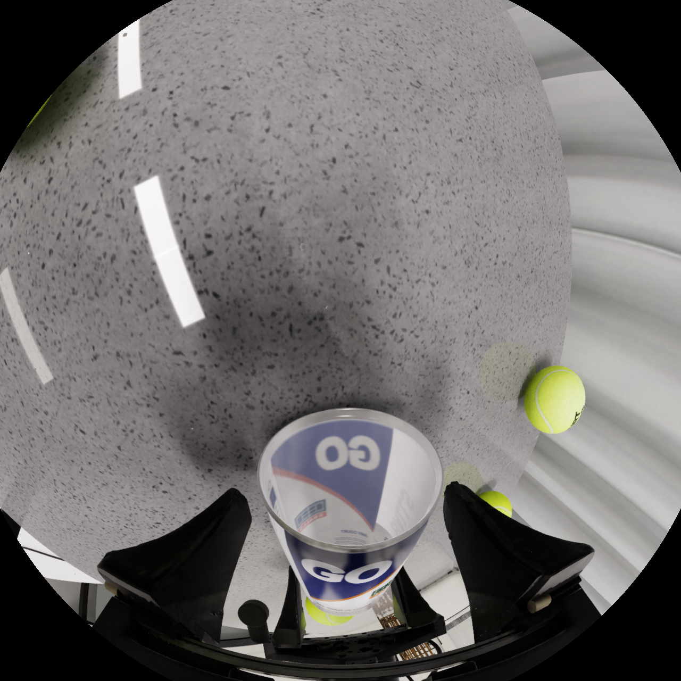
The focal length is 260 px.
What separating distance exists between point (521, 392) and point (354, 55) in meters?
0.295

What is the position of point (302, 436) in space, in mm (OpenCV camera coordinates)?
(-19, 48, 125)

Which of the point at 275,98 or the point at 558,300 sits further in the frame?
the point at 558,300

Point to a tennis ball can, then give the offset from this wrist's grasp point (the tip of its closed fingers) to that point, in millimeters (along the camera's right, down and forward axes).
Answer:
(347,505), offset (2, 45, 63)

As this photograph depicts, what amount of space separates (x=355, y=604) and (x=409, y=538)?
102 mm

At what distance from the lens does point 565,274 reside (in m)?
0.186

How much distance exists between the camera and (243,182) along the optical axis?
0.080m

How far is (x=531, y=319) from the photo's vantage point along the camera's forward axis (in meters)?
0.179

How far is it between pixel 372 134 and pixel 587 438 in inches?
16.44

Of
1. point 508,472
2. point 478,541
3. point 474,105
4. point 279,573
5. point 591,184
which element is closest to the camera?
point 478,541

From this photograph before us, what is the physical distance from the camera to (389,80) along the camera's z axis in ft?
0.257

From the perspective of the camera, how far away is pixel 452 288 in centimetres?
13.3

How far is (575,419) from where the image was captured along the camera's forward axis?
0.161 metres

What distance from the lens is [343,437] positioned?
13.7cm

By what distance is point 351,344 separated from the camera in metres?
0.122

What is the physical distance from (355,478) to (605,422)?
34.2cm

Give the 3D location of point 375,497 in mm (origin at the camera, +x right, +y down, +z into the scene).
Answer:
(23, 105, 152)

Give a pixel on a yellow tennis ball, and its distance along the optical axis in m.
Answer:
(546, 395), 0.178 m

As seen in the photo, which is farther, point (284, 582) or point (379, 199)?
point (284, 582)
